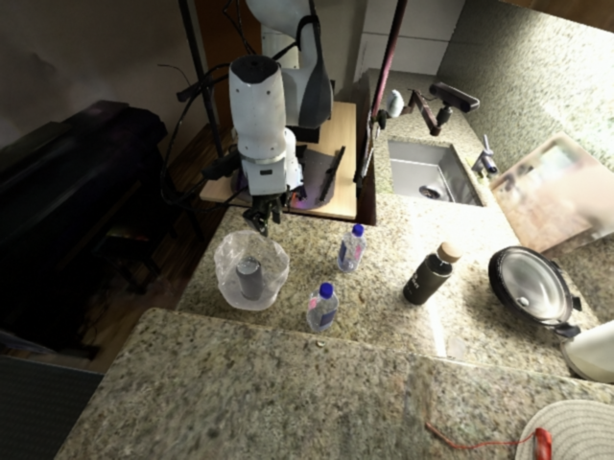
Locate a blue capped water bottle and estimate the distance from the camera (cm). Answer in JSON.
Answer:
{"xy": [323, 319], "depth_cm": 58.0}

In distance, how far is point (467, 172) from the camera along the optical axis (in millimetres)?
1212

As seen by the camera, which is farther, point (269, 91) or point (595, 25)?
point (595, 25)

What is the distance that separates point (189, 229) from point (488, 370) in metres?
2.085

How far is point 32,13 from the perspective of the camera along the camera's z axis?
1.311m

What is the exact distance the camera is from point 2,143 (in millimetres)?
1260

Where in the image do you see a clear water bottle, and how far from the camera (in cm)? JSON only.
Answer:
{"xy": [354, 245], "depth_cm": 67.7}

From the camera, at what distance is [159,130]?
177.1cm

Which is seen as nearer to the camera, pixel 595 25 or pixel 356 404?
pixel 356 404

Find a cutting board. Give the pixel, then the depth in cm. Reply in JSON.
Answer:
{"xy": [545, 218], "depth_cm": 85.9}

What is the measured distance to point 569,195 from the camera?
817 millimetres

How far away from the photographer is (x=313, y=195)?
1.085 meters

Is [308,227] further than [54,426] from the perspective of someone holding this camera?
No

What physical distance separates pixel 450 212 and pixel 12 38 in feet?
7.539

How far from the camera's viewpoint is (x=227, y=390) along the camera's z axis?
45.3 centimetres

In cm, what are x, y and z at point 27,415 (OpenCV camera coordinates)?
(-137.6, 91.4, 119.8)

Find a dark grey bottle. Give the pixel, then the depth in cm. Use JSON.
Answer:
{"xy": [417, 289], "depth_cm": 66.6}

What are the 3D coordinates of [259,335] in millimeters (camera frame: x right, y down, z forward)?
(-102, 227, 521)

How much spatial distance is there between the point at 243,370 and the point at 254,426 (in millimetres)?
93

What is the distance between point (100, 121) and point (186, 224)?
34.93 inches

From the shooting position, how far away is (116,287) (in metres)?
1.671
